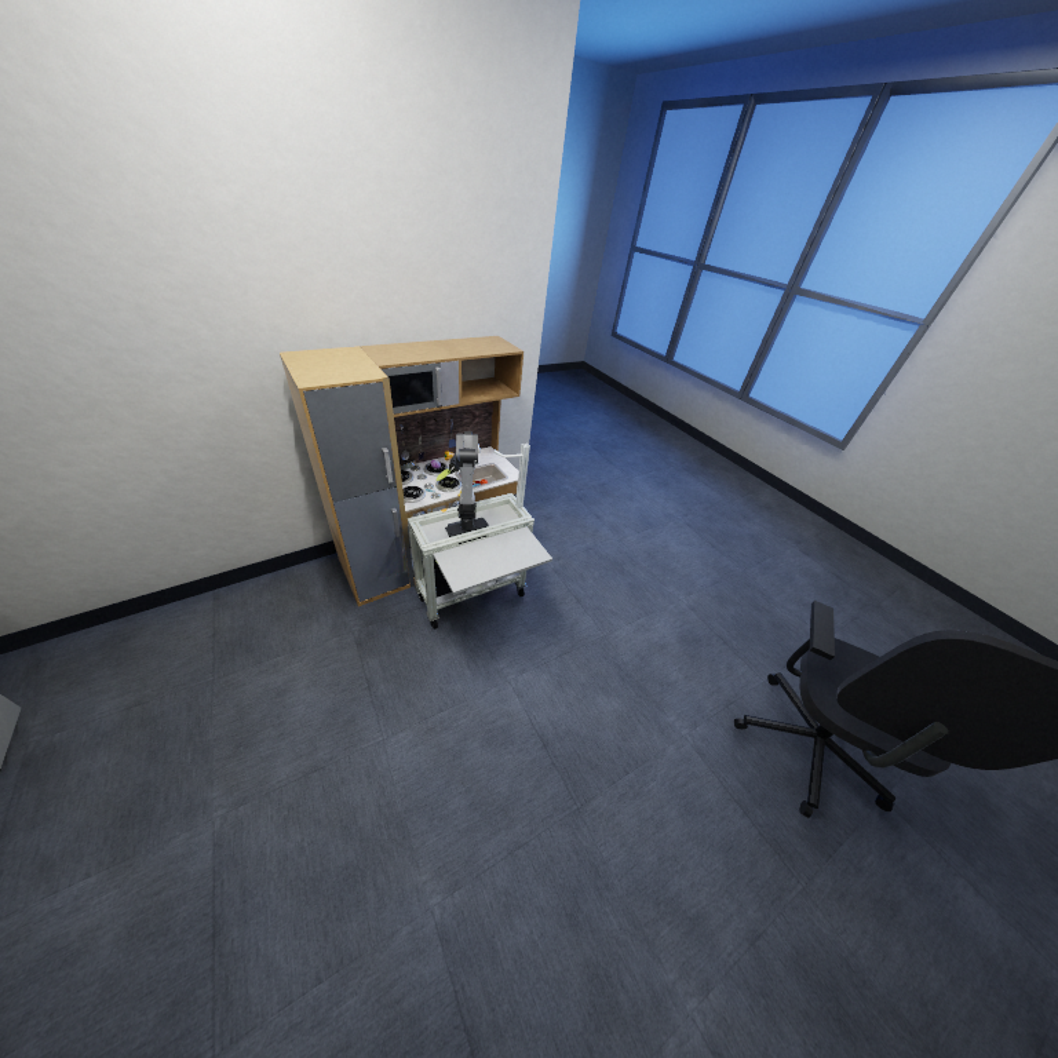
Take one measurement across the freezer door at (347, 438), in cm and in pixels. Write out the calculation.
Physical size ≈ 27.7 cm
Edge pixels: (318, 446), (388, 429)
Size in the image = √((388 − 318)² + (446 − 429)²) = 72 px
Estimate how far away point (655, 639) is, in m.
2.243
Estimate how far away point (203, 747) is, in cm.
162.1
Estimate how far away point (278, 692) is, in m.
1.816
